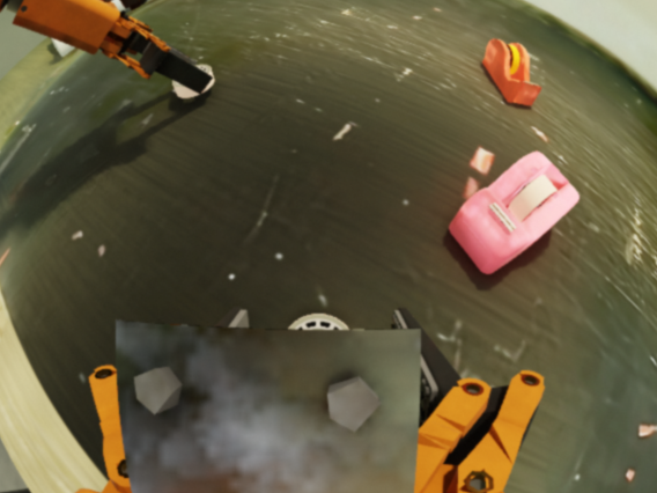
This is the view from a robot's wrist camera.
Could you work out the distance between the pink tape dispenser at column 475, row 222 and the orange tape dispenser at column 501, row 70? Round it. Tell me briefly. Answer: Looks like 24 centimetres.
Do you think the orange tape dispenser at column 501, row 70 or the pink tape dispenser at column 475, row 222 is closer to the camera? Tell me briefly. Answer: It looks like the pink tape dispenser is nearer.
At what distance from the camera does the spot at pixel column 154, row 321 appear? Round it. Tell me briefly. Answer: That's 19 centimetres.
the depth at the spot at pixel column 419, row 134? Round it. Tell me briefly. Answer: It's 26 centimetres away.
Tell me the distance between the camera and the spot at pixel column 82, row 155. Round it. Tell me briefly. Answer: It's roughly 27 centimetres from the lens.
Say how far the spot at pixel column 624, row 399 is from the spot at pixel column 87, row 480. Round it. Tell me briefly. Answer: Close to 43 centimetres.
From the spot at pixel column 82, row 155, how far is the spot at pixel column 154, row 321? Round it. Tell me briefly. Answer: approx 24 centimetres
Estimate the camera's range to the spot at pixel column 87, row 480. Round it. Tell me briefly. Answer: 13 centimetres, roughly.
